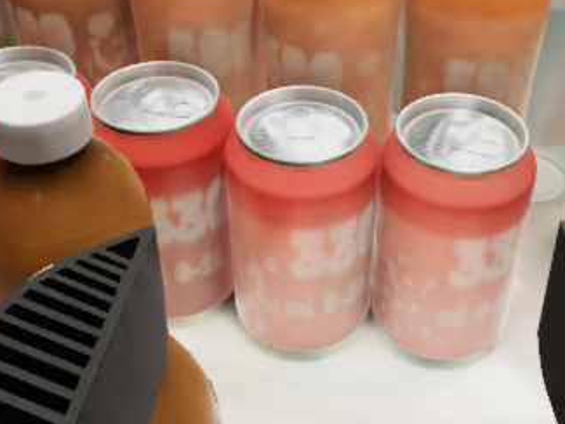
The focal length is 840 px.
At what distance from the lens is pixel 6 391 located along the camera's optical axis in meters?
0.104

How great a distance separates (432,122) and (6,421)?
0.274 m

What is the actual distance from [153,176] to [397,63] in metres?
0.163

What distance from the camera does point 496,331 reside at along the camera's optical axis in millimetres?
386

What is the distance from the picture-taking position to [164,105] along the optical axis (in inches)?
14.38

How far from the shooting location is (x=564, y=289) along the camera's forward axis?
0.123 meters

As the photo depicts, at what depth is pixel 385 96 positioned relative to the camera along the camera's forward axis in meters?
0.393

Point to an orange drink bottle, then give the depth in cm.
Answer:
(478, 42), 34.7 cm

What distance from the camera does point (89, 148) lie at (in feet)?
0.937

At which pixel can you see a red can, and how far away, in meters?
(438, 304), 0.362 meters

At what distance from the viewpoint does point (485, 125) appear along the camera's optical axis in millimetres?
351

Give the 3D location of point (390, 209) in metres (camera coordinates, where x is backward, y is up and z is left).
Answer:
(-0.349, 0.002, -0.046)

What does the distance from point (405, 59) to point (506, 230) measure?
96mm

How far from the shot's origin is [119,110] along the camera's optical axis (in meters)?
0.365

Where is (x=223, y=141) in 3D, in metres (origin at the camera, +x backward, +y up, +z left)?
(-0.362, 0.031, 0.024)
